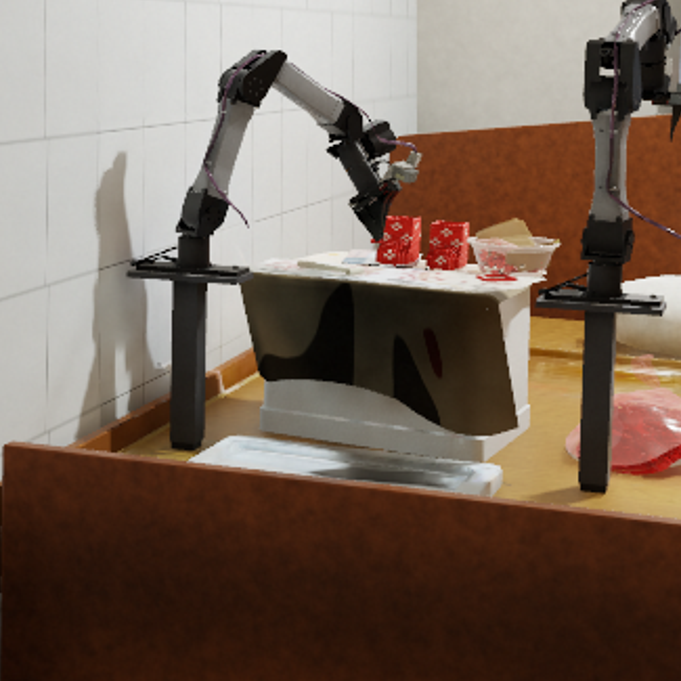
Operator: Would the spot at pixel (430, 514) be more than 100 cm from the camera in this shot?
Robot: Yep.
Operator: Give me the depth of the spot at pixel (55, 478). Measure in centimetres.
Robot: 270 cm.
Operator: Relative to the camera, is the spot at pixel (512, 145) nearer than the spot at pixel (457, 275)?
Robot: Nope.
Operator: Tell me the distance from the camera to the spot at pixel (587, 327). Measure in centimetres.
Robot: 298 cm.
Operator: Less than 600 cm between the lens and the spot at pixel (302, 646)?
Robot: Yep.
